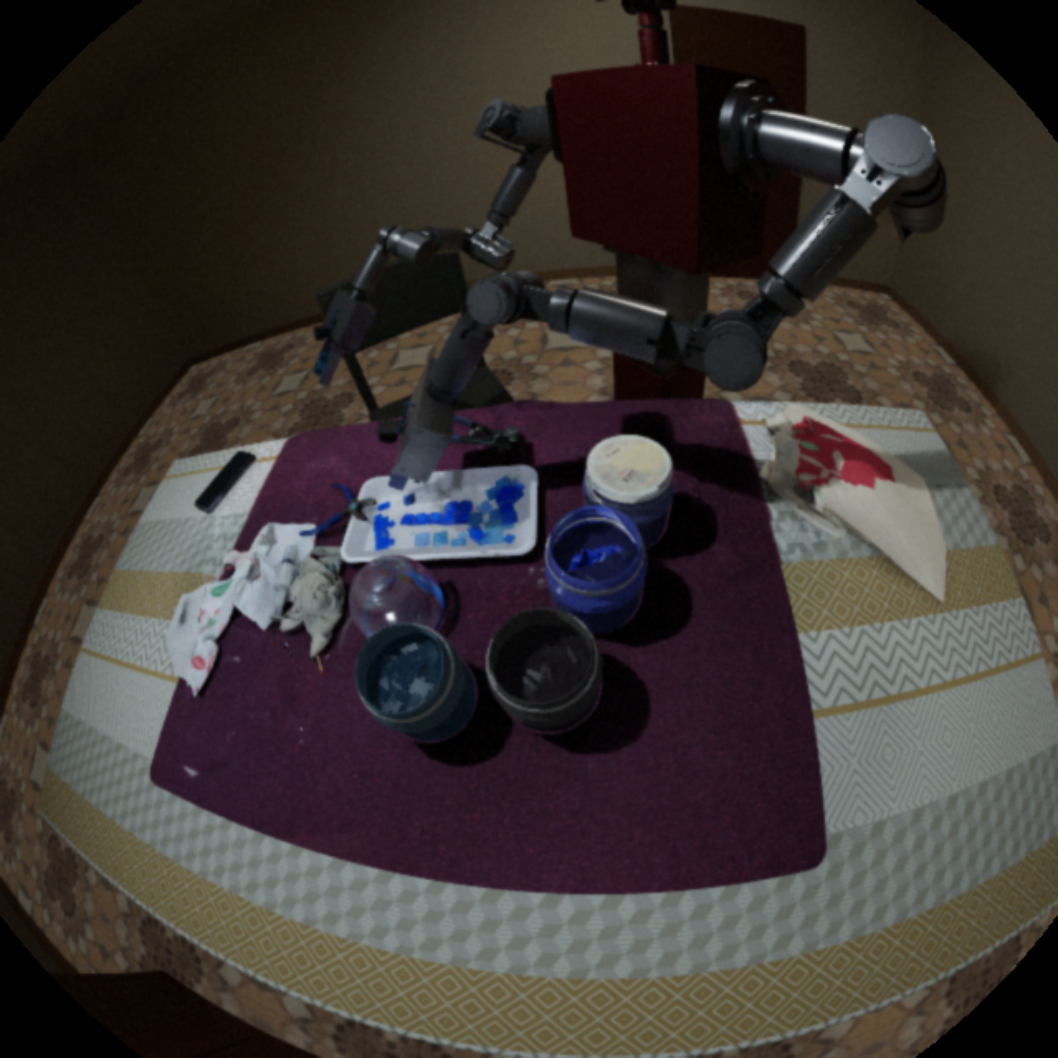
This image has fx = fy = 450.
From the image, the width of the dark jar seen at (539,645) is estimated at 10.5 centimetres.
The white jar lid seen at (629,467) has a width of 9.6 centimetres.
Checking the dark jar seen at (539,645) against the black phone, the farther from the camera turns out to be the black phone.
